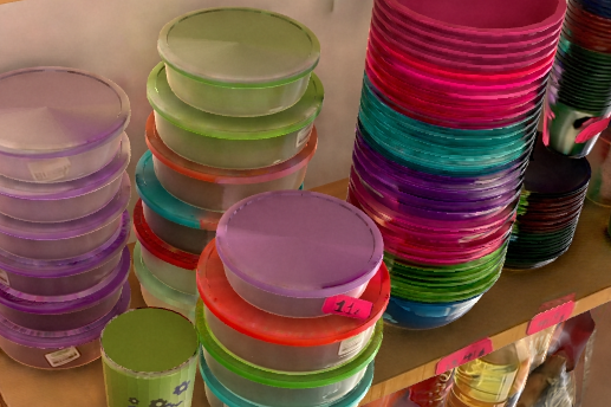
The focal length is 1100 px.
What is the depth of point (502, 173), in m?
0.899
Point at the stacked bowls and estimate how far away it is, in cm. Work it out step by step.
Position in the image: (434, 187)
Endpoints: (357, 121), (528, 162)
Apparent size = sqrt((528 - 357)^2 + (162 - 121)^2) = 176 px
Physical size: about 14.4 cm
Distance from the camera = focal length * physical size / apparent size = 1100 * 14.4 / 176 = 90.0 cm
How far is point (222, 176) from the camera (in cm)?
89.6
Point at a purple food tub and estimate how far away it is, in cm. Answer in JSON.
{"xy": [6, 165], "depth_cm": 83.7}
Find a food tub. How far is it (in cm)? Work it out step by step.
Position in the image: (210, 50)
Endpoints: (164, 61), (319, 61)
Apparent size = 319 - 164 = 155 px
Physical size: about 12.4 cm
Distance from the camera = focal length * physical size / apparent size = 1100 * 12.4 / 155 = 88.0 cm
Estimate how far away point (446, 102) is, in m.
0.845
